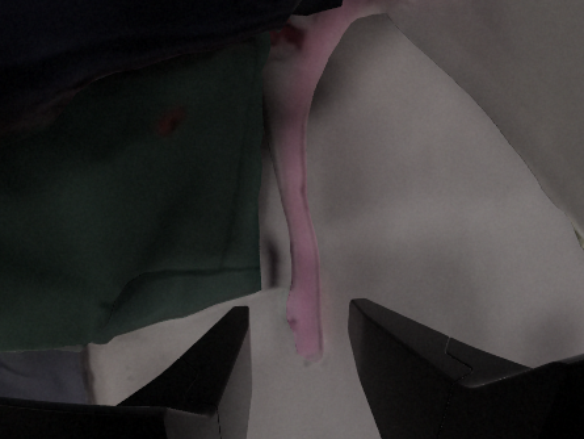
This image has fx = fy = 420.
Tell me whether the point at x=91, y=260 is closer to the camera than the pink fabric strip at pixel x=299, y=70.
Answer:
Yes.
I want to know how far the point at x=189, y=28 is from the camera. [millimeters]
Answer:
Around 77 millimeters.
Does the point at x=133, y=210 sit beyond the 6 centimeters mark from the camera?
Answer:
Yes.
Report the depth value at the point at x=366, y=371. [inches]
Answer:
Somewhere near 3.7 inches.
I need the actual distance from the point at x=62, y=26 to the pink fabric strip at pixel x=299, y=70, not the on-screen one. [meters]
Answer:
I get 0.084 meters.
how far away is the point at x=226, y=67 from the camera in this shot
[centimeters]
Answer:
I'd say 11.0 centimeters.
